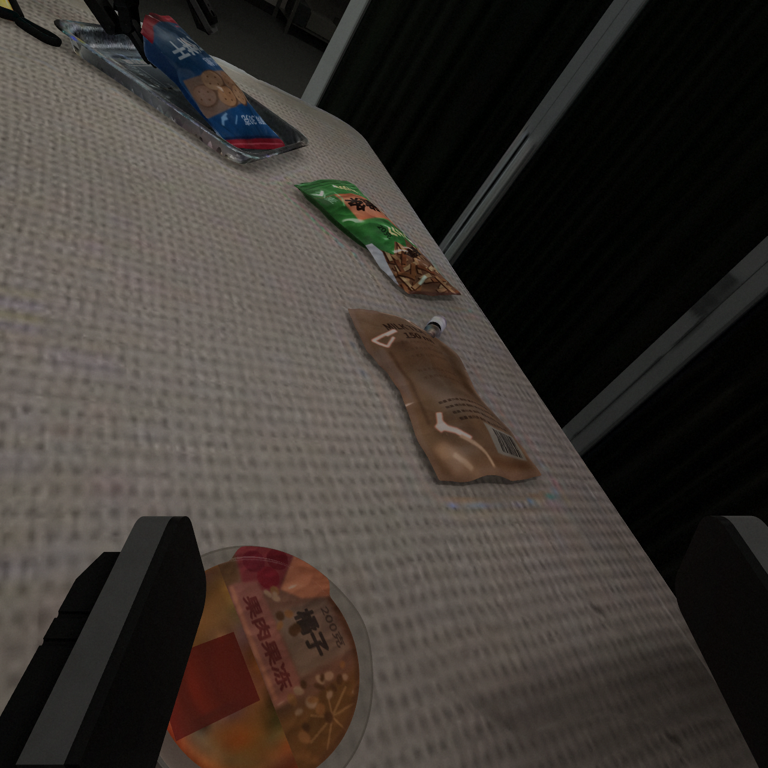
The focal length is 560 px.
What's the depth of the brown drink pouch at pixel 481,443 in this frame?
[A] 412 mm
[B] 636 mm
[C] 267 mm
[A]
how much to nudge the hand left or right for the brown drink pouch at pixel 481,443
[A] left by 62 mm
[B] right by 62 mm
[B]
How far is the spot at 375,334 from my fingertips?
[A] 376 mm
[B] 111 mm
[C] 205 mm
[D] 690 mm
[A]
How far are the gripper fingertips from the spot at 350,692?
[A] 339 mm
[B] 214 mm
[C] 86 mm
[D] 136 mm
[D]
